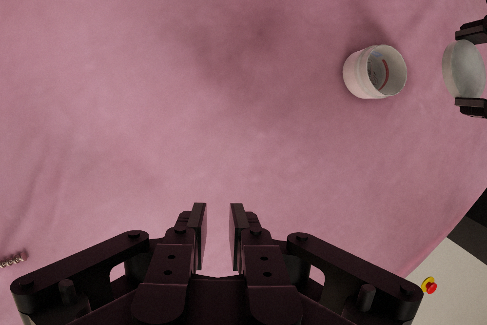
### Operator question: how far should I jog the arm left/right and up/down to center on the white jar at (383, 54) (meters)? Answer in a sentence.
To center the white jar at (383, 54) on the tool axis, the gripper moves 0.157 metres right and 0.122 metres up.

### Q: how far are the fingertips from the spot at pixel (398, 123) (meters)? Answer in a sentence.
Measured at the fingertips, my distance to the spot at pixel (398, 123) is 0.239 metres.

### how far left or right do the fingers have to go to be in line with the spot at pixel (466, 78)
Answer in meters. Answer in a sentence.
The side offset from the fingertips to the spot at pixel (466, 78) works out to 0.211 metres right.

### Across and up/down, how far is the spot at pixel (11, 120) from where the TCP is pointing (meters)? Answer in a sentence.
To line the gripper up with the spot at pixel (11, 120), it should move 0.232 metres left and 0.061 metres up.

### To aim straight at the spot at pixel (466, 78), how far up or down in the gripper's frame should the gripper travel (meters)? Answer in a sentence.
In gripper coordinates, the vertical delta from the gripper's pointing axis to the spot at pixel (466, 78) is 0.104 metres up.

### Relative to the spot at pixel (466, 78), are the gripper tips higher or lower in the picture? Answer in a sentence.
In the picture, the gripper tips appear lower than the spot at pixel (466, 78).

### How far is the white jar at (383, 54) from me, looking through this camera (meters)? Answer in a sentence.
Along the camera's viewing axis, the white jar at (383, 54) is 0.216 metres out.

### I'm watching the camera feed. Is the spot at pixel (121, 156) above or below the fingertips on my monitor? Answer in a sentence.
In the picture, the spot at pixel (121, 156) is above the fingertips.

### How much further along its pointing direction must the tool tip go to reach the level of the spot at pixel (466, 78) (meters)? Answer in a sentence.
The along-axis distance from the fingertips to the spot at pixel (466, 78) works out to 0.040 metres.

